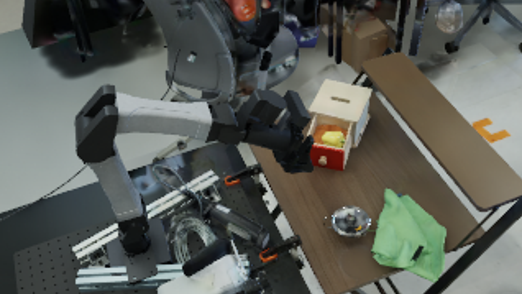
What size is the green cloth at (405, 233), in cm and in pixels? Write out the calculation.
Actual span ≈ 17.1 cm
Edges: (377, 224), (443, 246)
Span in the image = √((443 − 377)² + (246 − 224)²) = 70 px
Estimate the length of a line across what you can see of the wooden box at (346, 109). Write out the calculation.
Actual span ≈ 17.4 cm
Edges: (317, 95), (367, 120)
Span in the image = √((367 − 317)² + (120 − 95)²) = 56 px
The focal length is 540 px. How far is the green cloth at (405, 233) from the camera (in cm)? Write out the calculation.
Distance = focal length × actual span ÷ span in the image = 540 × 17.1 ÷ 70 = 131.9 cm
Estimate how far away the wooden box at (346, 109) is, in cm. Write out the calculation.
Distance = focal length × actual span ÷ span in the image = 540 × 17.4 ÷ 56 = 167.8 cm
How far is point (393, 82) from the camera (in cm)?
160.2
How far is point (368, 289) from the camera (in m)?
2.089
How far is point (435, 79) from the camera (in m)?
2.892
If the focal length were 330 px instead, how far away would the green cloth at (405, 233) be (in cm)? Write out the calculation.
Distance = focal length × actual span ÷ span in the image = 330 × 17.1 ÷ 70 = 80.6 cm
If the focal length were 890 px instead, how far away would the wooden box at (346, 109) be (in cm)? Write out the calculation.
Distance = focal length × actual span ÷ span in the image = 890 × 17.4 ÷ 56 = 276.5 cm
